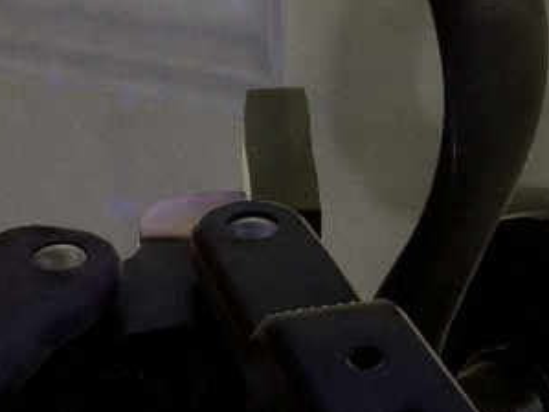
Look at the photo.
The photo places pixel column 441, row 273 at a depth of 0.20 metres.
The photo places pixel column 340, row 197 at a depth of 0.29 metres.
The photo places pixel column 228, row 0 at a depth of 0.31 metres.
The photo places pixel column 392, row 230 at a depth of 0.28 metres.
The photo places pixel column 474, row 251 at a depth of 0.20 metres.
